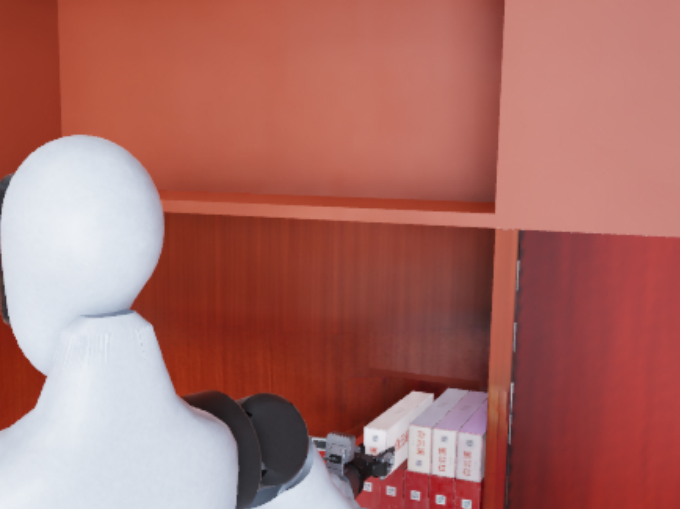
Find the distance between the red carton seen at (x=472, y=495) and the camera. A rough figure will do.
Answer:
The red carton seen at (x=472, y=495) sits about 5 ft away.
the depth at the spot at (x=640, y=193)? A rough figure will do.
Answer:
The depth is 5 ft.
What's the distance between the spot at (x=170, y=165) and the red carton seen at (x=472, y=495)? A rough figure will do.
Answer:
I'd say 4 ft.
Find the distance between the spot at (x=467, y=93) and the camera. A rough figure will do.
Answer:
Close to 6 ft.
